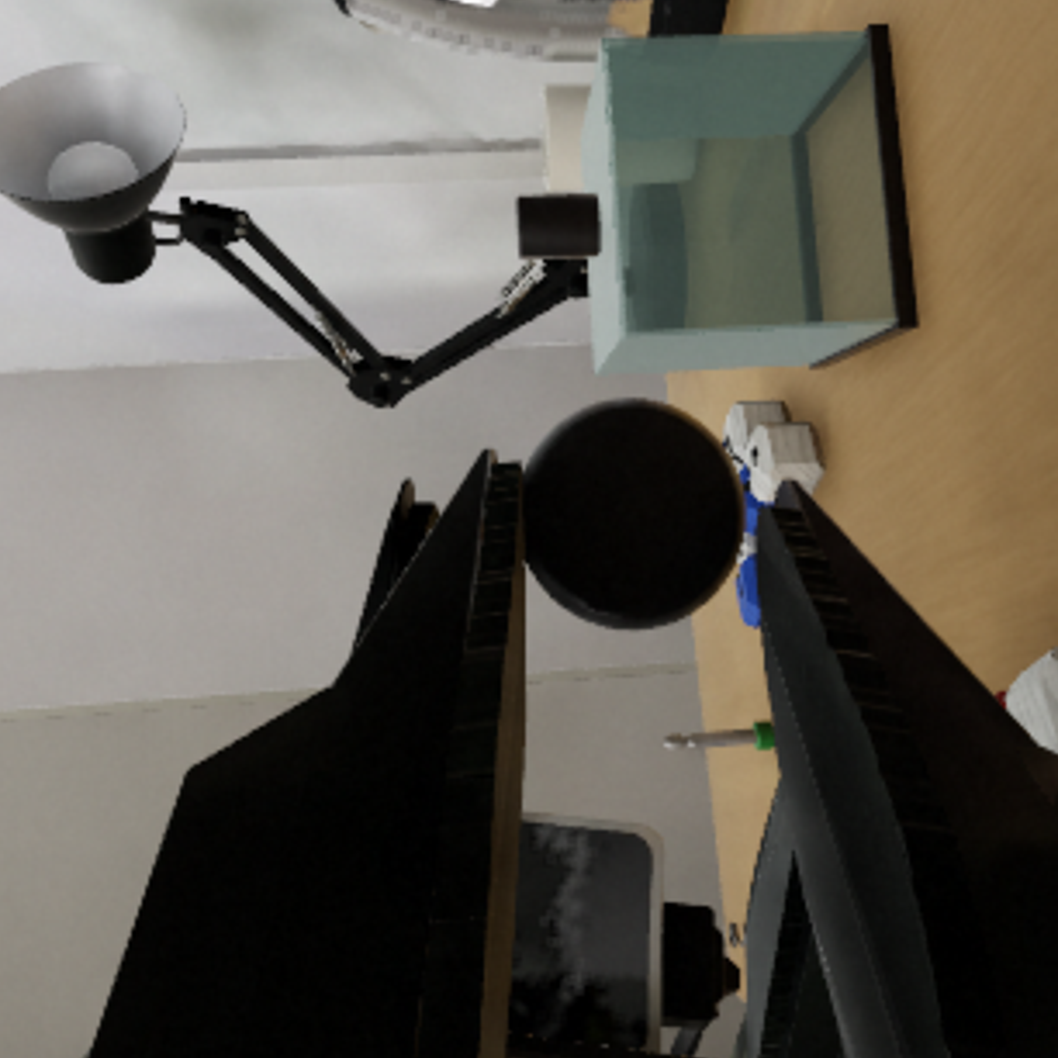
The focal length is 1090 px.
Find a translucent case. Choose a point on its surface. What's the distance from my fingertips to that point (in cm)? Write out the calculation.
Where the fingertips would meet: pixel (629, 491), depth ≈ 8.5 cm
Translucent case: pixel (745, 198), depth ≈ 35.8 cm
Ahead = object depth - fingertip depth = 35.8 - 8.5 = 27.3 cm
Right of the fingertips ≈ 5.2 cm
Down from the fingertips ≈ -6.6 cm
Straight-line distance = √(ahead² + right² + down²) = √(27.3² + 5.2² + (-6.6)²) = 28.6 cm
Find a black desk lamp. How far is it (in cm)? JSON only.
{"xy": [39, 129], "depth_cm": 71.1}
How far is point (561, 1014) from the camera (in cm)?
18.7
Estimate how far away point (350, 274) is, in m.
1.133
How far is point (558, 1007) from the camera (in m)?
0.188
